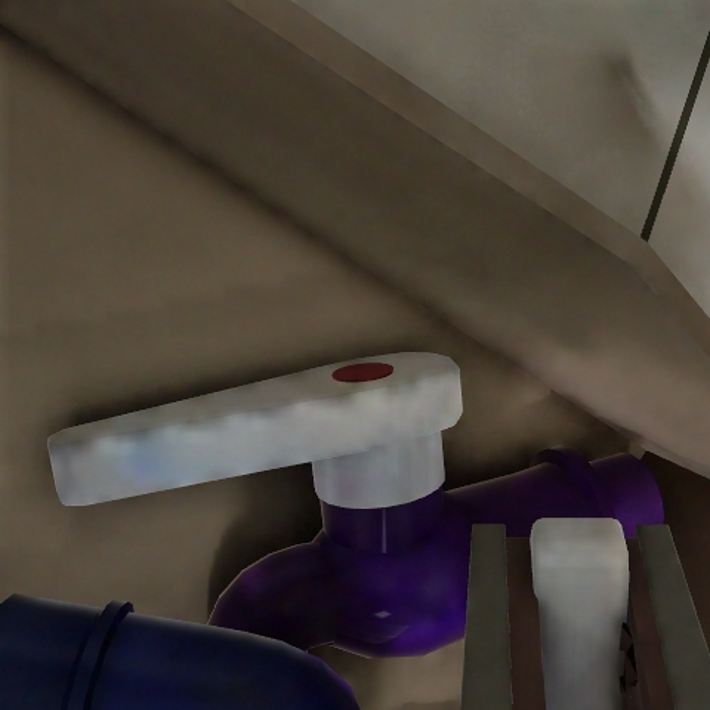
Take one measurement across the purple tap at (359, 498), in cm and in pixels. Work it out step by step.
True size: about 4.8 cm
Edges: (327, 365), (398, 656)
Apparent size = sqrt((398 - 327)^2 + (656 - 365)^2) = 300 px
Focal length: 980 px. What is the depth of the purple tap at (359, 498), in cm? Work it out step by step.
Distance = focal length * true size / apparent size = 980 * 4.8 / 300 = 15.7 cm
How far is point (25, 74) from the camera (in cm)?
13.3
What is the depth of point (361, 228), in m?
0.147
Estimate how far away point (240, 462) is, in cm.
14.3
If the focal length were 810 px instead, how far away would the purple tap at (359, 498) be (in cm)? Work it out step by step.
Distance = focal length * true size / apparent size = 810 * 4.8 / 300 = 13.0 cm
